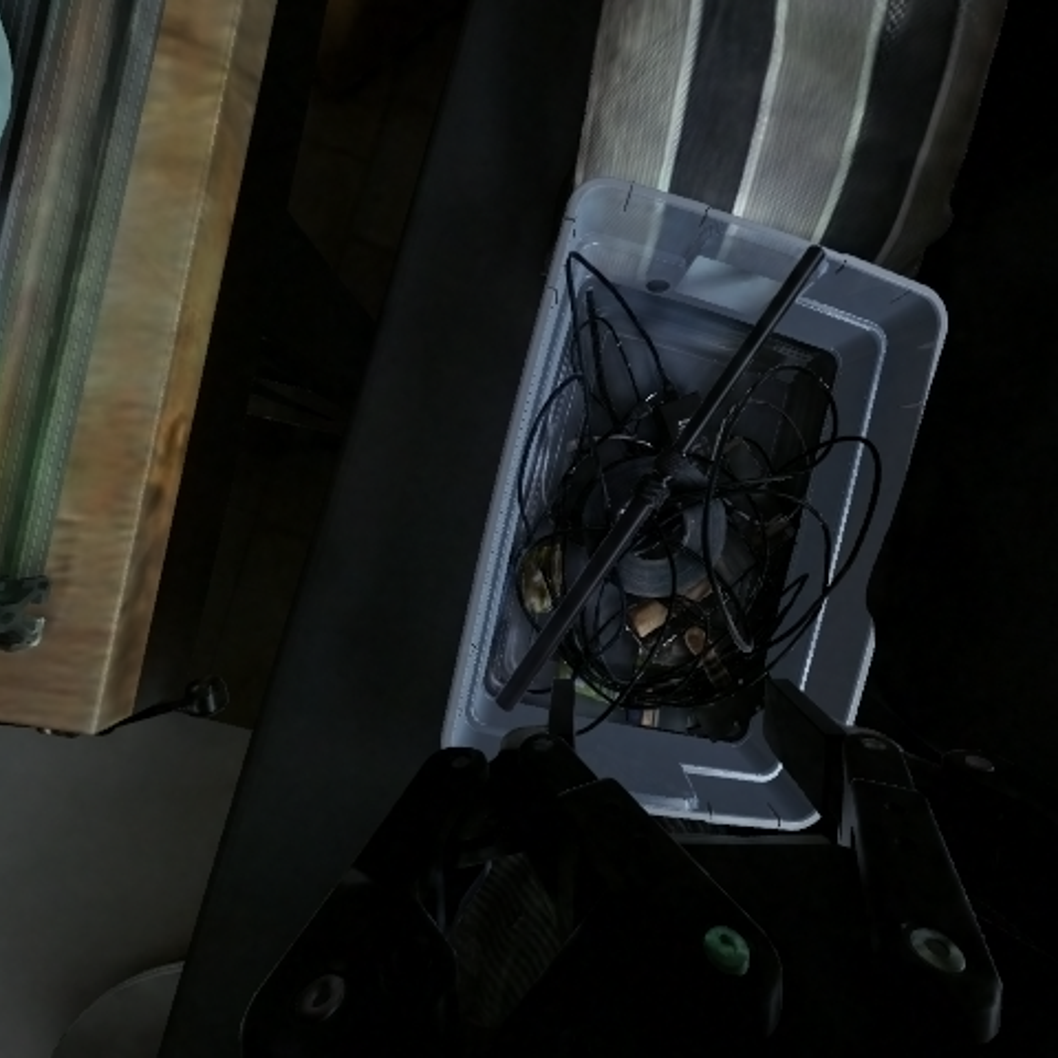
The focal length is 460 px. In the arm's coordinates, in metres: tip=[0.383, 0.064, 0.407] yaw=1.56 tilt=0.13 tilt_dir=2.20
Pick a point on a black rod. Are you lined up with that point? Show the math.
Black rod: at (642, 505)
Where the gripper would land: (564, 567)
Gap right in the picture ≈ 0.071 m
Gap up in the picture ≈ 0.072 m
Picture right, in the arm's axes = (cos(yaw), sin(yaw)) = (cos(1.56), sin(1.56)) = (0.011, 1.000)
Picture up, in the arm's axes = (-sin(yaw), cos(yaw)) = (-1.000, 0.011)
Move = gap right × picture right + gap up × picture up = 0.071 × (0.011, 1.000) + 0.072 × (-1.000, 0.011) = (-0.071, 0.072) m
New position = tip + move = (0.383, 0.064) + (-0.071, 0.072) = (0.312, 0.136) m
Distance to move = √((-0.071)² + 0.072²) = 0.101 m
Lined up (within 0.02 m)? 0.101 ≥ 0.02, so no
